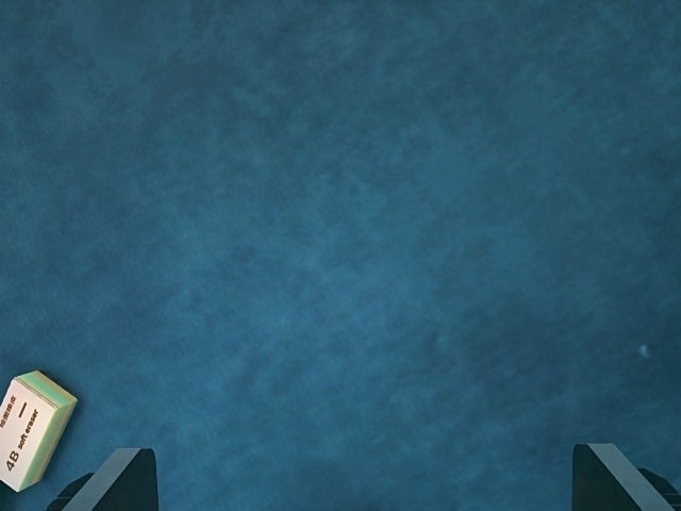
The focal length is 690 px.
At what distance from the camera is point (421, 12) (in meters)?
0.24

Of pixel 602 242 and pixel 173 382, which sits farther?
pixel 173 382

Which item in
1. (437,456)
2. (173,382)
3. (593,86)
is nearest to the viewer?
(593,86)

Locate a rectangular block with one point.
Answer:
(25, 440)

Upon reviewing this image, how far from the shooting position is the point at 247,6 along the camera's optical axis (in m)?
0.26

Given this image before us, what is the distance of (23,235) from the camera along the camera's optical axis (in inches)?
11.69

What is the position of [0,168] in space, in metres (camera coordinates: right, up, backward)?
(-0.147, 0.038, -0.299)

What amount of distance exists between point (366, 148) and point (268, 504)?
5.61 inches

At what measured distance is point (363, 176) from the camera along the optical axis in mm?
253

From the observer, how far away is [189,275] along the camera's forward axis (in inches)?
10.85

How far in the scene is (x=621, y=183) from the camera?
0.23 metres

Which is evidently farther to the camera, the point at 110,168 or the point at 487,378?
the point at 110,168

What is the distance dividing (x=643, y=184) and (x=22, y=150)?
0.24 metres

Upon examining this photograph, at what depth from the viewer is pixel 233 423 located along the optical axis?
27.4 cm

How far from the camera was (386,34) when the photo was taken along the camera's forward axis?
24.8 centimetres

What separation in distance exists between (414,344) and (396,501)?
0.06m

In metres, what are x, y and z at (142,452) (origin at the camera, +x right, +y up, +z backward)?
(-0.039, -0.039, -0.137)

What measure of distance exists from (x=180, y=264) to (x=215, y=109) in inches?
2.48
